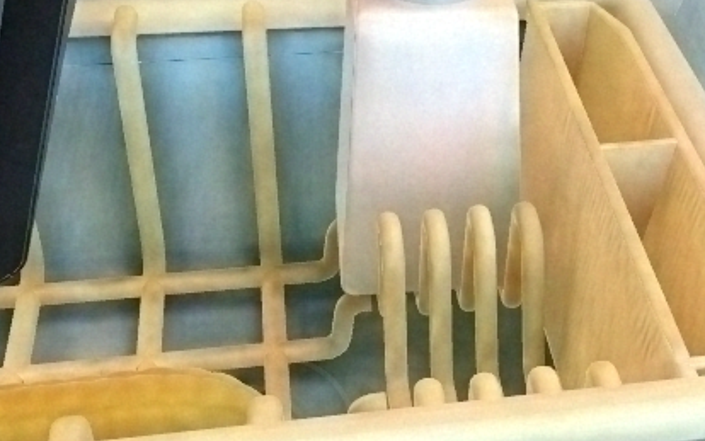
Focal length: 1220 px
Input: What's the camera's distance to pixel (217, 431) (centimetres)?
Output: About 15.7 centimetres from the camera.
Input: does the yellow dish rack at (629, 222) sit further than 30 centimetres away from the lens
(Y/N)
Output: N
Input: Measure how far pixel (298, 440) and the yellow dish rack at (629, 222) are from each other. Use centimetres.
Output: Roughly 6.7 centimetres in a straight line.
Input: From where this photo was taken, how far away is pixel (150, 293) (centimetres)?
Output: The camera is 26.1 centimetres from pixel (150, 293).
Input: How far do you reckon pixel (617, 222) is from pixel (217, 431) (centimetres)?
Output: Just about 7.3 centimetres.
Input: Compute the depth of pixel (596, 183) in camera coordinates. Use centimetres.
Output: 20.1 centimetres or so.
